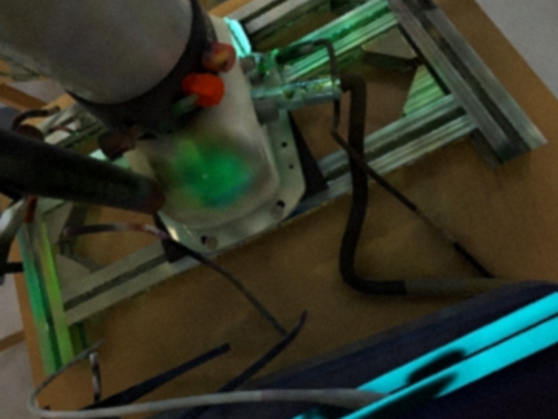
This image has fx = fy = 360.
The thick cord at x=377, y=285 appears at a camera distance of 35.1cm.
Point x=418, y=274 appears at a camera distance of 36.5cm.
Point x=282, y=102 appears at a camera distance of 29.8cm.
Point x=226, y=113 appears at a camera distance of 26.5cm.
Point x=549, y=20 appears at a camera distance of 110.6cm.
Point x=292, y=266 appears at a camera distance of 38.4cm.
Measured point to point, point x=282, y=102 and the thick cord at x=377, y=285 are 18.3cm apart.
